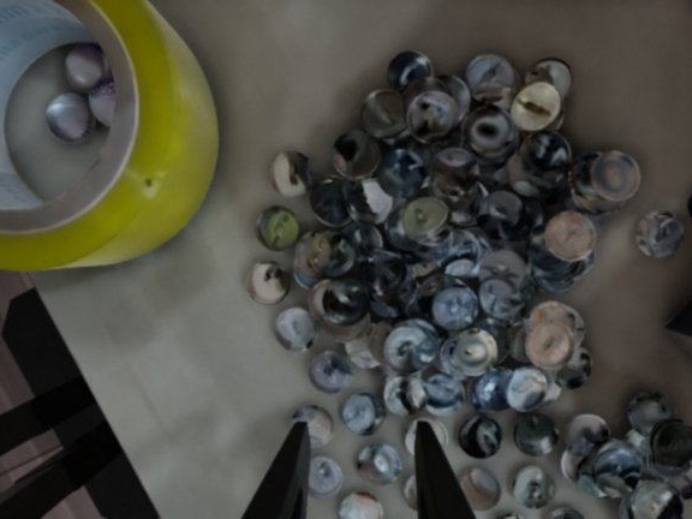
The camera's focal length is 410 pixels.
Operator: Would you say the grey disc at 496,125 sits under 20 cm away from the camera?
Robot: yes
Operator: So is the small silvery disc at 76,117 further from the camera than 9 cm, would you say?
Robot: yes
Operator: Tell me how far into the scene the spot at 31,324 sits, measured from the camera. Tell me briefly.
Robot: Depth: 97.7 cm.
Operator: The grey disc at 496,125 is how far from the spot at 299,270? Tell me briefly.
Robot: Somewhere around 10.5 cm.
